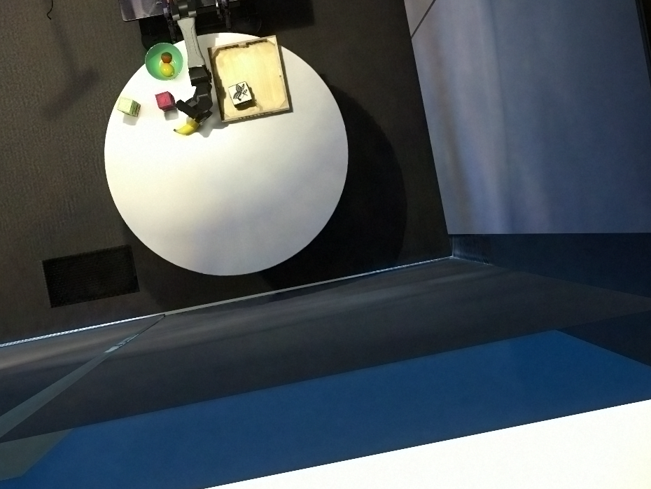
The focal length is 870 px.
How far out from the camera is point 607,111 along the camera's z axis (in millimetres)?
1975

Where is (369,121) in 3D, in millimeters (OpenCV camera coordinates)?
(221, -611, 4326)

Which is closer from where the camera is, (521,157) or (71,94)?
(521,157)

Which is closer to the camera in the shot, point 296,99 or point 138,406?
point 138,406

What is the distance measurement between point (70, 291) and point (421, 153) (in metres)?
1.872

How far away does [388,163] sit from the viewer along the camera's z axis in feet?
14.219

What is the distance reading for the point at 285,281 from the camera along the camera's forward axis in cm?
432.7

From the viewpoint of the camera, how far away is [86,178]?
4.279 metres

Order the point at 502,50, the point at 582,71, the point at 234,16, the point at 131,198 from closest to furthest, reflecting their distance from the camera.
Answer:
1. the point at 582,71
2. the point at 502,50
3. the point at 131,198
4. the point at 234,16

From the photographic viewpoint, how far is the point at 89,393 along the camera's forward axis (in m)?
2.141

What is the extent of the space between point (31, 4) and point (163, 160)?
1.335m

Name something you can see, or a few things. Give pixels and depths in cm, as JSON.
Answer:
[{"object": "green bowl", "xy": [160, 48], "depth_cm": 350.7}]

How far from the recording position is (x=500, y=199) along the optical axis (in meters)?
3.133

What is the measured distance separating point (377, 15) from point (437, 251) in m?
1.208

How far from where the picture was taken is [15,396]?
7.556 feet

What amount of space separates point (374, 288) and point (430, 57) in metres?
1.123

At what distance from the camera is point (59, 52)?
4262 mm

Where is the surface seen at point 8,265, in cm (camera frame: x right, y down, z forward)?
(-156.7, 10.2, 427.4)
